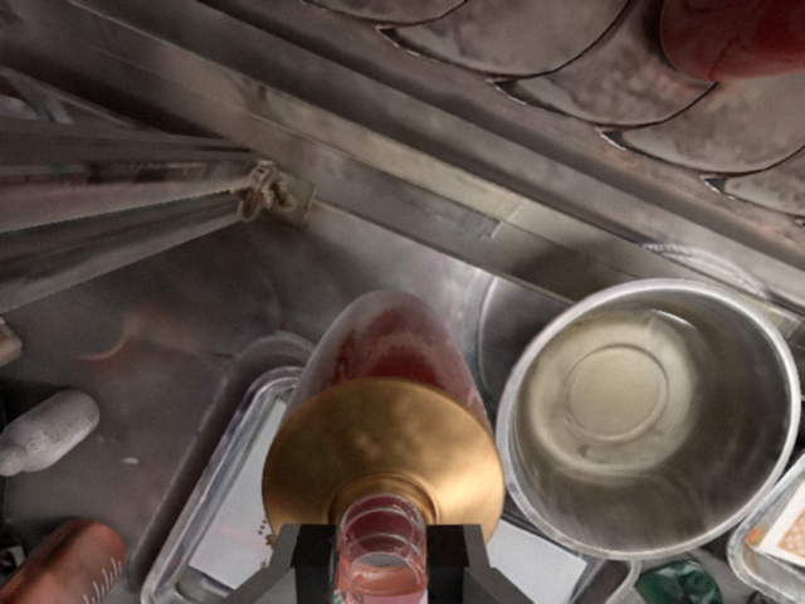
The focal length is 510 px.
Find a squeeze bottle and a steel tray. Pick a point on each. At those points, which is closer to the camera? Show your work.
Squeeze bottle: at (43, 446), depth ~ 32.9 cm
Steel tray: at (224, 462), depth ~ 38.1 cm
Depths: 32.9 < 38.1
Closer: squeeze bottle
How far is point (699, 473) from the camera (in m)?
0.388
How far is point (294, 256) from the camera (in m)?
0.366
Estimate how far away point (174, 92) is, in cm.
36.3
